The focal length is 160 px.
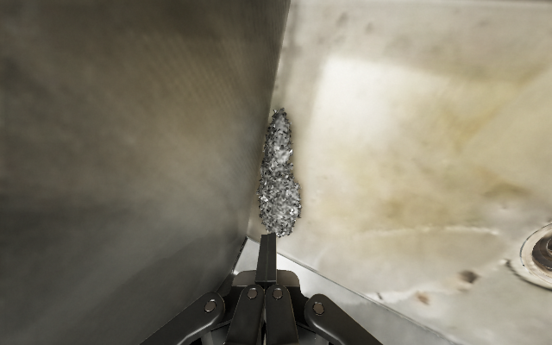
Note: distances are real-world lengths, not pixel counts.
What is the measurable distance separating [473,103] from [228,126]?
0.191 metres

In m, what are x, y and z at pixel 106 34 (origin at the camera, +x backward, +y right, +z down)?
(-0.051, -0.054, -0.044)

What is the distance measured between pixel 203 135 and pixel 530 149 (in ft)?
0.788

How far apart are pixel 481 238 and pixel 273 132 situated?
22.1 cm

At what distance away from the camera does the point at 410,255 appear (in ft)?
0.581

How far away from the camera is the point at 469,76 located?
0.121 meters

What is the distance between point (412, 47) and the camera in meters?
0.127

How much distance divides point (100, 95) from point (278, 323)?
107 mm

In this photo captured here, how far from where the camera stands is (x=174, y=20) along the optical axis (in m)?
0.067

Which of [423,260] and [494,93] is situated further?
[423,260]

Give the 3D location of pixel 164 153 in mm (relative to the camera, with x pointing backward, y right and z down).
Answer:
(-83, -58, -10)

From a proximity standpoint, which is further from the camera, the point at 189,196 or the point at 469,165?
the point at 469,165

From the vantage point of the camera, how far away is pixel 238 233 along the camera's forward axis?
0.738 feet

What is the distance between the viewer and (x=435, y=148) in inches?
5.56

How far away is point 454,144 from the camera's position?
0.446 feet

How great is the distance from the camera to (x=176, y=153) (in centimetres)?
9.0

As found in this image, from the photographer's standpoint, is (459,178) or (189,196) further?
(459,178)
